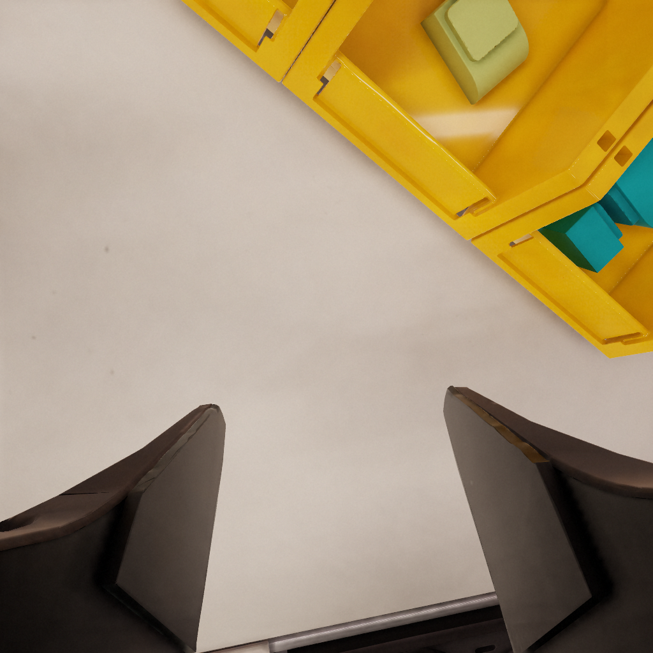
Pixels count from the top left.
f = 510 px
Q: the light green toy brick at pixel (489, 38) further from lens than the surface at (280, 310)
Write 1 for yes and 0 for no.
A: 0
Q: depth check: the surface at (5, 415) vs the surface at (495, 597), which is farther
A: the surface at (495, 597)
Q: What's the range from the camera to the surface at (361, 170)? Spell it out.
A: two hundred seventy-one millimetres
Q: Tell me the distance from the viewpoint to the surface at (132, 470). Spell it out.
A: ninety-eight millimetres
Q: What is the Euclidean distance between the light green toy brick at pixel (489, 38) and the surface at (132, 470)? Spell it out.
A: two hundred forty millimetres
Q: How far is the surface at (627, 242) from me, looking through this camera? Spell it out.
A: three hundred seven millimetres
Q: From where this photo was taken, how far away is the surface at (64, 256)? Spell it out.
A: two hundred sixty-one millimetres
